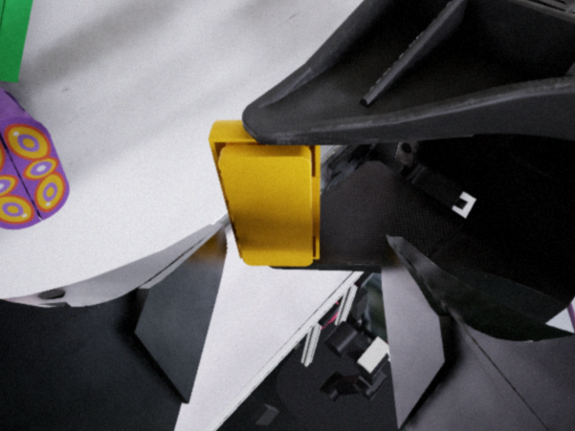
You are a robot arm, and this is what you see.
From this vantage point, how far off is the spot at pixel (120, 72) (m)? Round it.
0.25 m
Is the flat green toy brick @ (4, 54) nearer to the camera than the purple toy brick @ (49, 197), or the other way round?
the flat green toy brick
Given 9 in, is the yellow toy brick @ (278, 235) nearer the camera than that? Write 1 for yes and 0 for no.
1
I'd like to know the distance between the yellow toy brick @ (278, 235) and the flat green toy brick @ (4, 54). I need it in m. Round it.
0.13 m
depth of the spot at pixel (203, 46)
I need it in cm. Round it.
28 cm
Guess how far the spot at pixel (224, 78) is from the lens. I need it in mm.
311 mm
